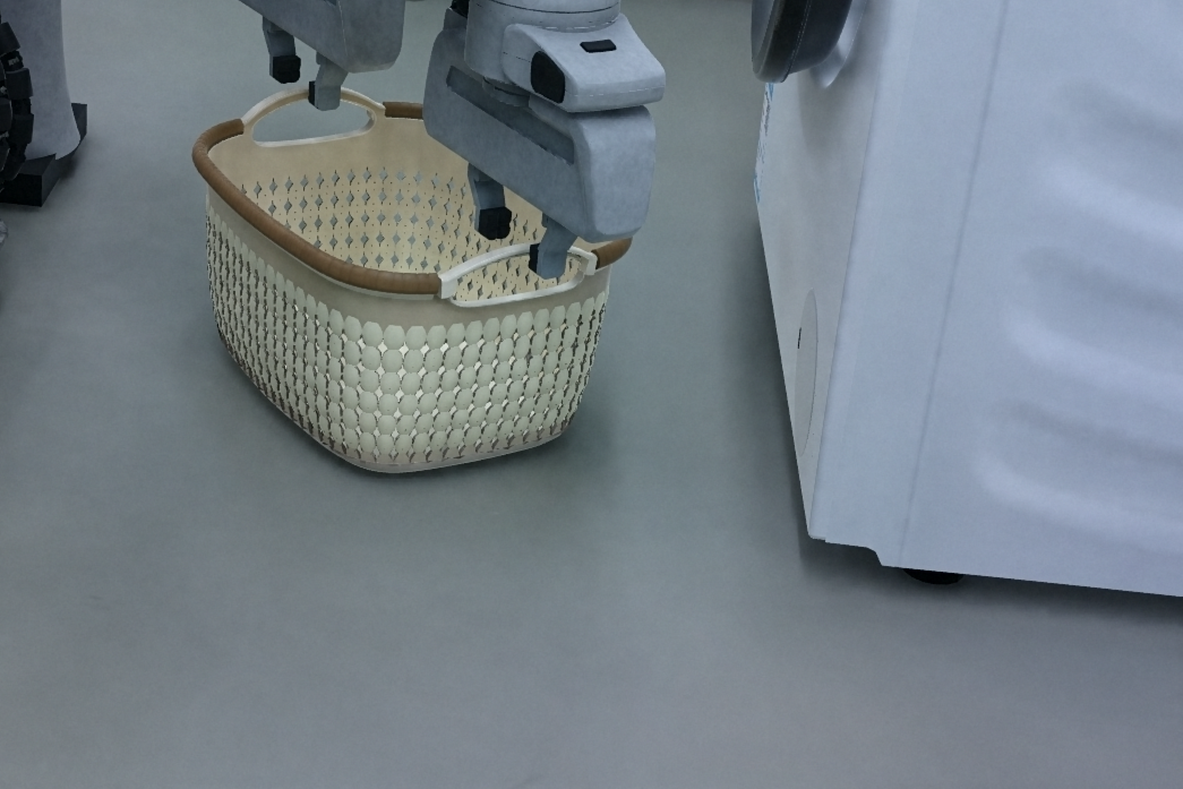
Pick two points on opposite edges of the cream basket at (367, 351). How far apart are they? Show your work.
Actual span ≈ 30.3 cm
Opposite edges: (192, 161), (578, 405)
Span in the image = sqrt((578 - 192)^2 + (405 - 161)^2) = 457 px
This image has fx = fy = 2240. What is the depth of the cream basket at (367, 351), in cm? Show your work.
Depth = focal length * actual span / span in the image = 2240 * 30.3 / 457 = 148.5 cm
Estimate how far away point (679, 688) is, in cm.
126.0
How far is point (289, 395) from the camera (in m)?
1.468
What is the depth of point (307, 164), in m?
1.607
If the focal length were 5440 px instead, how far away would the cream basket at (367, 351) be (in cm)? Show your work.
Depth = focal length * actual span / span in the image = 5440 * 30.3 / 457 = 360.7 cm
